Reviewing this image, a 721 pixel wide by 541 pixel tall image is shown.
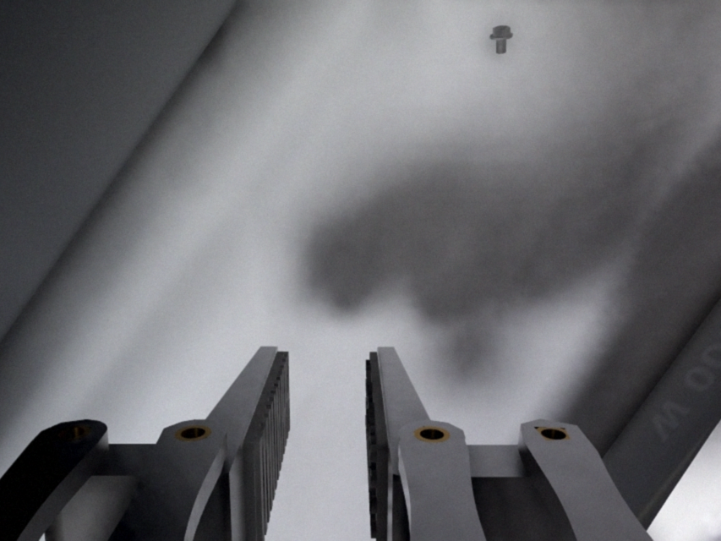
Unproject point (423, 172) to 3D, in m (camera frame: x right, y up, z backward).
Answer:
(0.022, 0.035, -0.223)

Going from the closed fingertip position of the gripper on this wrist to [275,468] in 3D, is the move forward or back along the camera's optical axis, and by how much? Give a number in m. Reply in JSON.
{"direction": "back", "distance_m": 0.028}

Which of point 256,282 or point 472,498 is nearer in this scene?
point 472,498

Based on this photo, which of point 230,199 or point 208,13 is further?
point 230,199

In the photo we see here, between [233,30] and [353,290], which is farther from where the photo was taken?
[353,290]

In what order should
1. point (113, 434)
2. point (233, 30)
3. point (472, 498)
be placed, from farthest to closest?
point (113, 434) > point (233, 30) > point (472, 498)

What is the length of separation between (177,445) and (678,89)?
0.201m

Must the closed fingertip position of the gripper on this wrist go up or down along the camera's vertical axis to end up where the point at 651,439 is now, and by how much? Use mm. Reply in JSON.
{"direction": "down", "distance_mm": 28}

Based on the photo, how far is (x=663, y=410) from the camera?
0.742 feet

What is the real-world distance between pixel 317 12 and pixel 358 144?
4.6cm

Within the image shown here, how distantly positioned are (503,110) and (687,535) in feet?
0.463

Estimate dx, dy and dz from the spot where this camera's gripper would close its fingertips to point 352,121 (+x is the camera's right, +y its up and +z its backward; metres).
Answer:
(0.006, 0.085, -0.054)

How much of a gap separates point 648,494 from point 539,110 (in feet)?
0.435

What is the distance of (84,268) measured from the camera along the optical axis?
9.22 inches

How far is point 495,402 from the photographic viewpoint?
0.811 ft

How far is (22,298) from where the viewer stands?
0.741 ft

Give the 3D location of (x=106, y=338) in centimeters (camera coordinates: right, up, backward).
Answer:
(-9.9, -2.7, -24.2)

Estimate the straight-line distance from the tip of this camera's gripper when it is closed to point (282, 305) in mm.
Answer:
78

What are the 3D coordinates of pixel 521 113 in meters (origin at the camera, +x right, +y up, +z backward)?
(0.056, 0.054, -0.217)

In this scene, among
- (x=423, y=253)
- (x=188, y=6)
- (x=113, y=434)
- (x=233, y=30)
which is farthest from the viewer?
(x=113, y=434)

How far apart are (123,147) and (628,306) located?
190 millimetres

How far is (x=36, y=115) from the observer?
13.3 cm

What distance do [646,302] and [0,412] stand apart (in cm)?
25.8

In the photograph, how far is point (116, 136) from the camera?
7.55 inches

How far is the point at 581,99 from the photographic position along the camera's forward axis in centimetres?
21.6

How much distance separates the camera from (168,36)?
6.76 inches

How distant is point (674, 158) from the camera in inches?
8.69
